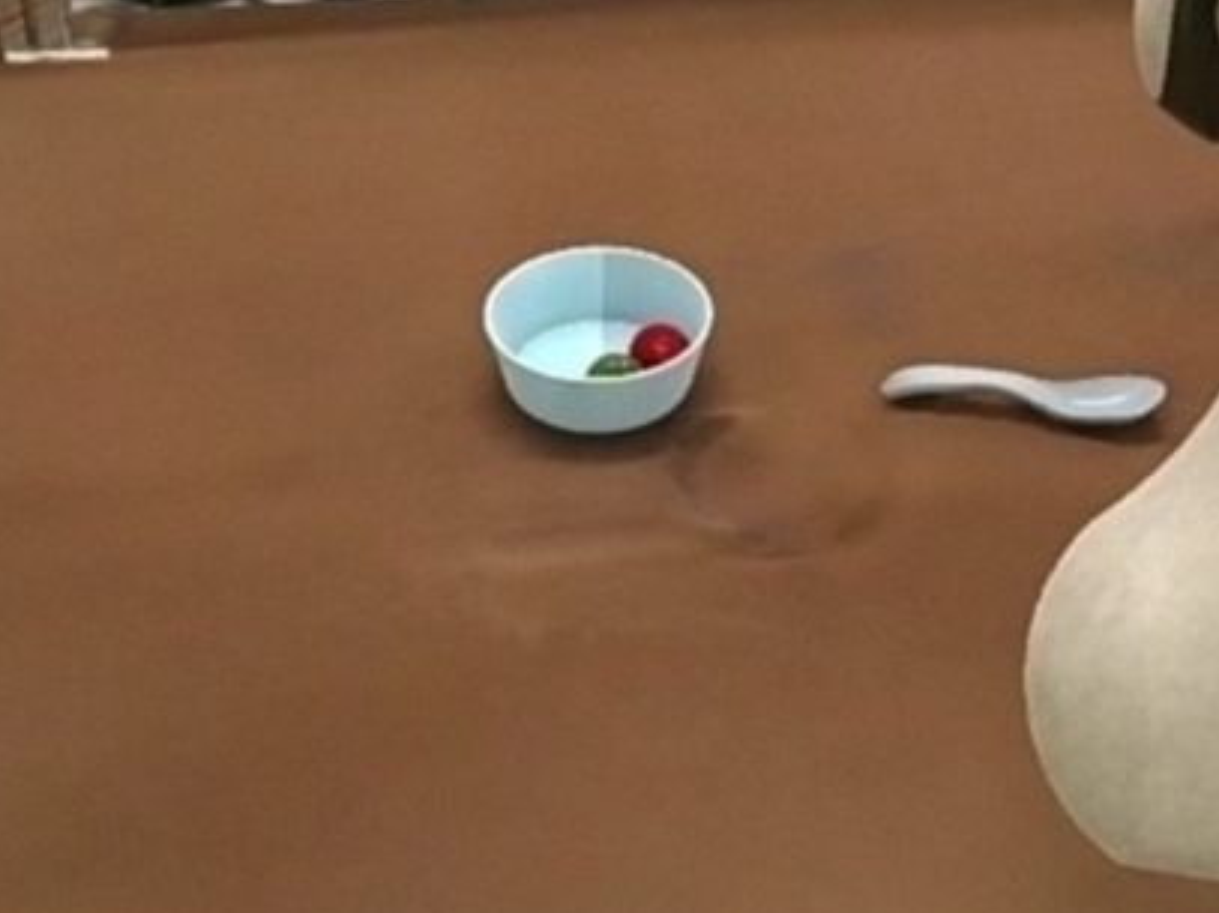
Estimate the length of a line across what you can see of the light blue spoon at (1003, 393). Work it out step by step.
Physical size ≈ 14.8 cm
Opposite edges: (880, 386), (1158, 403)
Apparent size = √((1158 − 880)² + (403 − 386)²) = 279 px
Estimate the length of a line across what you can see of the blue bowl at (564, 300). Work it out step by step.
Physical size ≈ 11.3 cm
Opposite edges: (491, 339), (703, 339)
Apparent size = 703 − 491 = 212 px
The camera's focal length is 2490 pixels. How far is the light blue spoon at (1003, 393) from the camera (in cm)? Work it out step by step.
Depth = focal length × physical size ÷ apparent size = 2490 × 14.8 ÷ 279 = 132.1 cm
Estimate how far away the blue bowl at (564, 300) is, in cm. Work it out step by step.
Depth = focal length × physical size ÷ apparent size = 2490 × 11.3 ÷ 212 = 132.7 cm
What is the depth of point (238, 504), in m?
1.24
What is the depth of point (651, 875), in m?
1.06
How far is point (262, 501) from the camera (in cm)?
124.6
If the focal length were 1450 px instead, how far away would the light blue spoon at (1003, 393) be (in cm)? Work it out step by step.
Depth = focal length × physical size ÷ apparent size = 1450 × 14.8 ÷ 279 = 76.9 cm
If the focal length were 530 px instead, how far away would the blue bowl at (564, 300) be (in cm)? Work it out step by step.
Depth = focal length × physical size ÷ apparent size = 530 × 11.3 ÷ 212 = 28.2 cm
